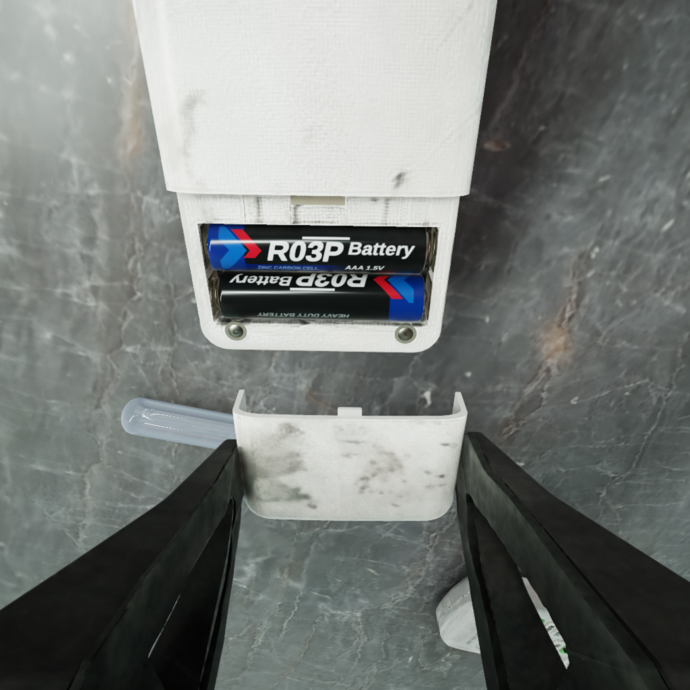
How far is the spot at (667, 168) from me, looking through this camera, in mm?
Answer: The distance from the camera to the spot at (667, 168) is 158 mm.
Which has the lower depth value, the spot at (272, 341) or the spot at (552, 548)?
Answer: Between the spot at (272, 341) and the spot at (552, 548), the one that comes first in depth is the spot at (552, 548).
Tell me how far into the scene the spot at (52, 542) sits, measured from the camera. (in mm)
Answer: The range from the camera to the spot at (52, 542) is 264 mm.
